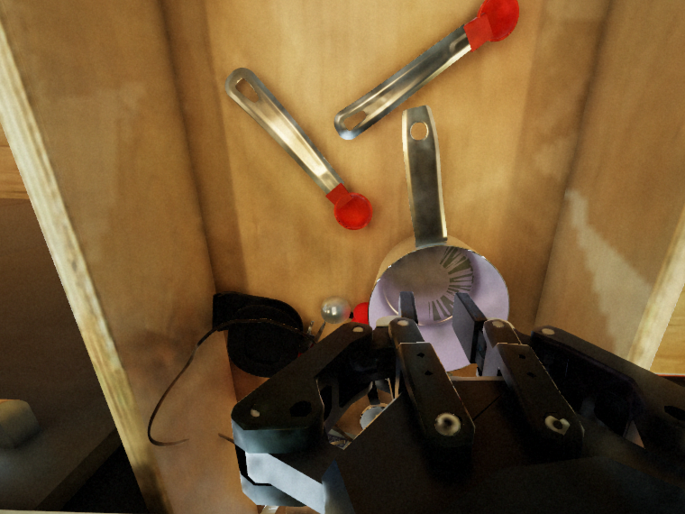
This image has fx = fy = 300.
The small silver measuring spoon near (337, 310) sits 22.0 centimetres from the camera.
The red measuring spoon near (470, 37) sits 15.0 centimetres from the camera.
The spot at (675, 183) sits 10.1 centimetres from the camera.
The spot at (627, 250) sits 12.3 centimetres from the camera.
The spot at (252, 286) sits 23.7 centimetres from the camera.
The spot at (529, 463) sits 5.9 centimetres from the camera.
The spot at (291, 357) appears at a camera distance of 23.6 centimetres.
